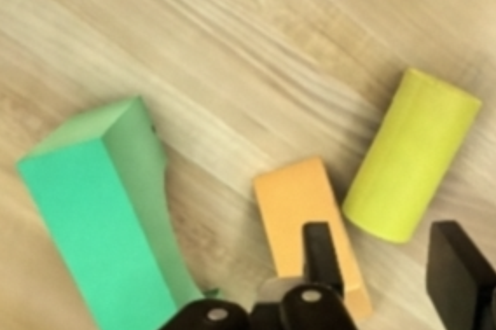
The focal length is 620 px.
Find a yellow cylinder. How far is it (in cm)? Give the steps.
Pixel: (402, 142)
Edges: (371, 233), (447, 82)
Size in the image = √((447 − 371)² + (233 − 82)²) = 169 px
Real size ≈ 7.8 cm
Distance = focal length × real size / size in the image = 620 × 7.8 / 169 = 28.6 cm
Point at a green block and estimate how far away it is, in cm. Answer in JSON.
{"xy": [109, 180], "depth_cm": 24.2}
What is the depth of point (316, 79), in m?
0.302
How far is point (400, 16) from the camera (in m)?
0.291
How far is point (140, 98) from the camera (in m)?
0.300
